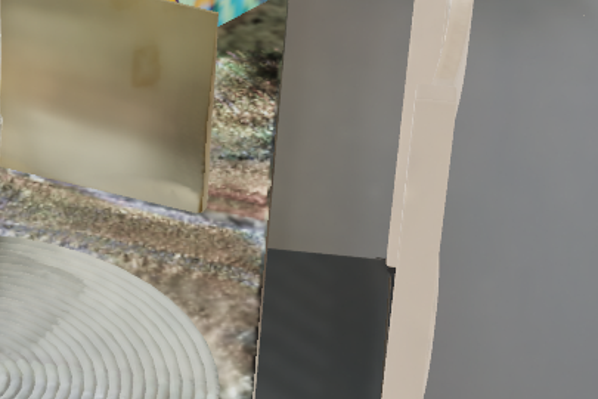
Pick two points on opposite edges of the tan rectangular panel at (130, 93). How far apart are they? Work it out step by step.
True span ≈ 17.1 cm
Endpoints: (0, 63), (212, 113)
Span in pixels = sqrt((212 - 0)^2 + (113 - 63)^2) = 218 px
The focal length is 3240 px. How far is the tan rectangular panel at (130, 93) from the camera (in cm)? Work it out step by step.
Distance from the camera = focal length * true span / span in pixels = 3240 * 17.1 / 218 = 254.1 cm
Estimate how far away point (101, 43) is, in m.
2.432
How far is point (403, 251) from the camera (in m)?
2.570
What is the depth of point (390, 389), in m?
2.641
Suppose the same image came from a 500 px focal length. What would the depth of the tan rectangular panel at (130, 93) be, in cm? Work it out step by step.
Distance from the camera = focal length * true span / span in pixels = 500 * 17.1 / 218 = 39.2 cm
